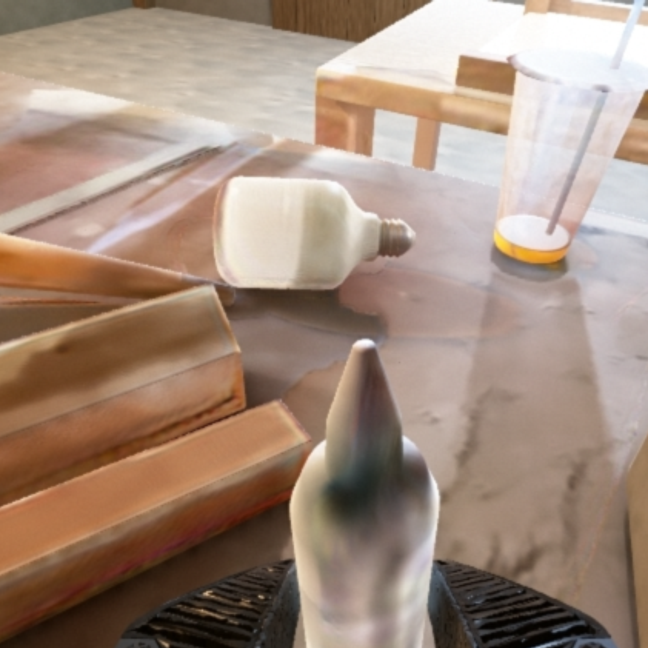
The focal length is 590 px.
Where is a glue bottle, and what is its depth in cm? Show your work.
Pixel: (371, 590)
Opposite edges: (290, 502), (438, 502)
Apparent size = 438 - 290 = 148 px
Physical size ≈ 3.1 cm
Depth = focal length * physical size / apparent size = 590 * 3.1 / 148 = 12.4 cm
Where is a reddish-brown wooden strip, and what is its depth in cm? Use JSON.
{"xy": [85, 531], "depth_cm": 21.7}
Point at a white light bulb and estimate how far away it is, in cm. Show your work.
Pixel: (280, 227)
Opposite edges: (213, 233), (415, 233)
Apparent size = 415 - 213 = 202 px
Physical size ≈ 13.3 cm
Depth = focal length * physical size / apparent size = 590 * 13.3 / 202 = 38.8 cm
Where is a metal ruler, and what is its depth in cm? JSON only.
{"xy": [11, 223], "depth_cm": 46.5}
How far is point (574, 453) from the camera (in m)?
0.316
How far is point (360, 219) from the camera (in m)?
0.393
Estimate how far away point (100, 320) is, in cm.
29.2
